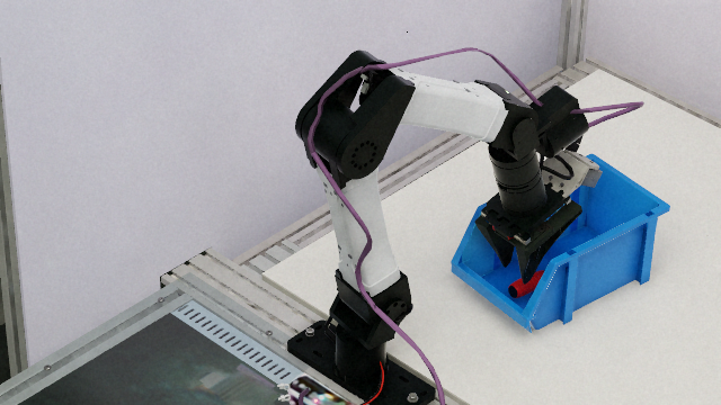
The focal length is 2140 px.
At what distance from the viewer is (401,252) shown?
2.858 metres

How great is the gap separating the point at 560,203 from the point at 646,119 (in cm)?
47.9

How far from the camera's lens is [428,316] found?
2.750 meters

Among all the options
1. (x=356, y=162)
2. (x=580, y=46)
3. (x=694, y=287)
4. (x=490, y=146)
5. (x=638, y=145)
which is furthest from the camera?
(x=580, y=46)

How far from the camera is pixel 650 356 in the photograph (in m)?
2.695

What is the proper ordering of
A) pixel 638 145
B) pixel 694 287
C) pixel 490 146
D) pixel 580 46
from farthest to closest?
pixel 580 46, pixel 638 145, pixel 694 287, pixel 490 146

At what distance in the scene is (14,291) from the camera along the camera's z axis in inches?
104.20

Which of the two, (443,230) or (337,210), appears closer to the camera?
(337,210)

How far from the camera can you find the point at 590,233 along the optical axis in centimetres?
289.3

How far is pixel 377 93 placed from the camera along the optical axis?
2395 millimetres

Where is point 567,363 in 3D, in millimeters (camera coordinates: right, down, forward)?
(259, 202, 2680)

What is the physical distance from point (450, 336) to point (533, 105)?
0.318 meters

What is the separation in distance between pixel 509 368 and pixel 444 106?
0.384 m

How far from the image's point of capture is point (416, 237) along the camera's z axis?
288.4cm

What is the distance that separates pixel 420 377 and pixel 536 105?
367mm

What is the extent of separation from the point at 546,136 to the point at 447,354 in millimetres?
304

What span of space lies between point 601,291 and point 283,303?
41.3 centimetres

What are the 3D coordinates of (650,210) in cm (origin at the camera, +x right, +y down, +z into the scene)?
(37.3, 1.1, 275.4)

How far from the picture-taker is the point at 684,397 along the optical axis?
8.638ft

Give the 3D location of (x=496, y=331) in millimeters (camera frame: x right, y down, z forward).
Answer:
(173, 164, 2729)

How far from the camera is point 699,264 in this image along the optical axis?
9.343 feet

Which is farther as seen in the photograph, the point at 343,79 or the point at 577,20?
the point at 577,20

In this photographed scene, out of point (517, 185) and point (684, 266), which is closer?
point (517, 185)
